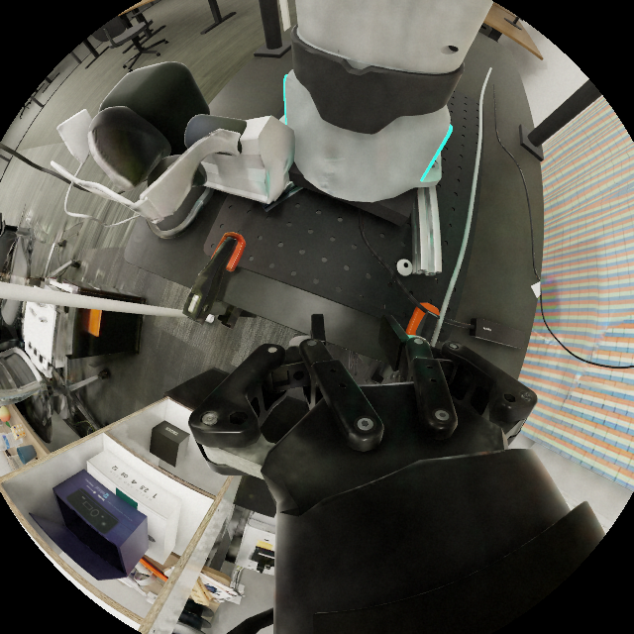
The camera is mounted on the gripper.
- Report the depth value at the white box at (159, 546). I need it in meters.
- ~0.285m
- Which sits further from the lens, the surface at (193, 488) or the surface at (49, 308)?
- The surface at (49, 308)
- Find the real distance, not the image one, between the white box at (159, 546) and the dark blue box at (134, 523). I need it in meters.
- ~0.109m
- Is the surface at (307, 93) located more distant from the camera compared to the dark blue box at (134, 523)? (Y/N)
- N
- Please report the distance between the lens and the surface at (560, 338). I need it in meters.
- ~0.570m
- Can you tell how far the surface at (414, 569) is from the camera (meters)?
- ~0.019m
